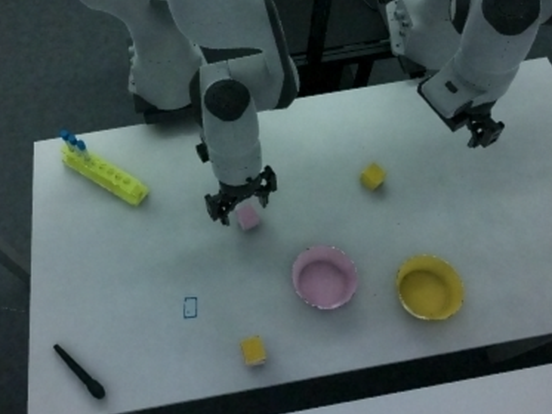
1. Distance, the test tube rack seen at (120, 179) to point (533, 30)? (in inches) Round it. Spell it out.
thirty-one inches
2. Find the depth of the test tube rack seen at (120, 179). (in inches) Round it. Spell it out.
forty-five inches
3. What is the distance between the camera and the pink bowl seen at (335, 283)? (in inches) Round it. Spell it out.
forty-three inches
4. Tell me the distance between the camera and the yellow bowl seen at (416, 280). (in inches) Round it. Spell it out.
forty-three inches
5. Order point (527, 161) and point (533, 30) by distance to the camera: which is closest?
point (533, 30)
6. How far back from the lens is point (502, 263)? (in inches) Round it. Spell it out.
forty-four inches
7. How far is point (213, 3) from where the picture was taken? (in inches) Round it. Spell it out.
twenty-five inches
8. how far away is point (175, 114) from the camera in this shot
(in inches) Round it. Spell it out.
forty-seven inches
